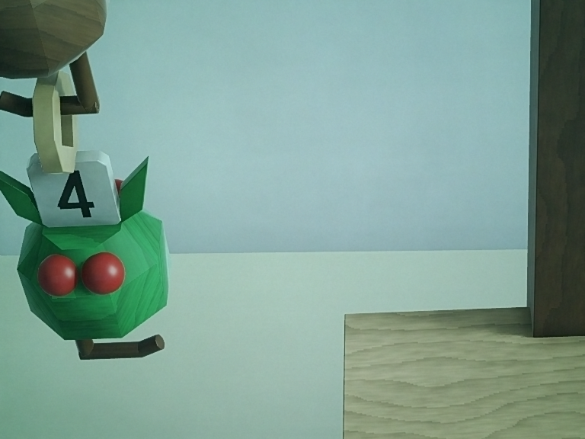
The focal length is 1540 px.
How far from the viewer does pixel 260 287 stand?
64.0 centimetres

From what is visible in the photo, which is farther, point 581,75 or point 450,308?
point 450,308

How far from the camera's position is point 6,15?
1.050ft

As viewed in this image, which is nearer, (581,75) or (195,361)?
(581,75)

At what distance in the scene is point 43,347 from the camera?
0.63m

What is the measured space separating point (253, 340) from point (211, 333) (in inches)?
0.71

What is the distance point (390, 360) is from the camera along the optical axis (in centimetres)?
39.7

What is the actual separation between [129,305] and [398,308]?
0.826 ft

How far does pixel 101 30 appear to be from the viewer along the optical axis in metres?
0.34

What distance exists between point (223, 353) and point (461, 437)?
0.816ft

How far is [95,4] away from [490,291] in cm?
32.9

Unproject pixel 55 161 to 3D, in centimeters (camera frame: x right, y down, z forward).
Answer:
(-5.5, -1.3, 35.8)

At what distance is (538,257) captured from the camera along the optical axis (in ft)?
1.24

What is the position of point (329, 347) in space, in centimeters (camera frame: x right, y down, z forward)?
(1.5, 5.1, 61.4)

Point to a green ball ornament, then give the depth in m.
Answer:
(123, 256), 0.384 m

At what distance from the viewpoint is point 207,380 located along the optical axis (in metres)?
0.61

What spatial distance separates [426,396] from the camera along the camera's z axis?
0.39 m

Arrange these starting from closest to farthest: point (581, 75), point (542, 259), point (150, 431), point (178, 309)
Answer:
point (581, 75) < point (542, 259) < point (150, 431) < point (178, 309)
